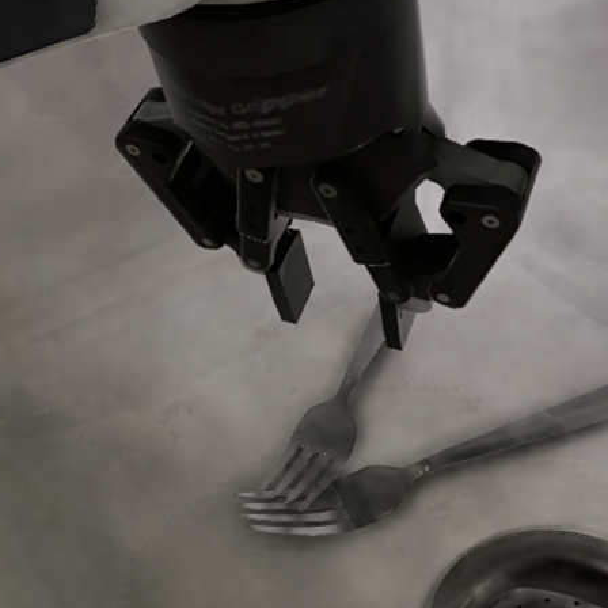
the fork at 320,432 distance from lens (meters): 0.370
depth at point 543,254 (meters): 0.450
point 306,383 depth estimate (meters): 0.398
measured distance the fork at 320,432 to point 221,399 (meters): 0.054
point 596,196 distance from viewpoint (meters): 0.426
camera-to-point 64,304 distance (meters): 0.387
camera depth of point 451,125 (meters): 0.474
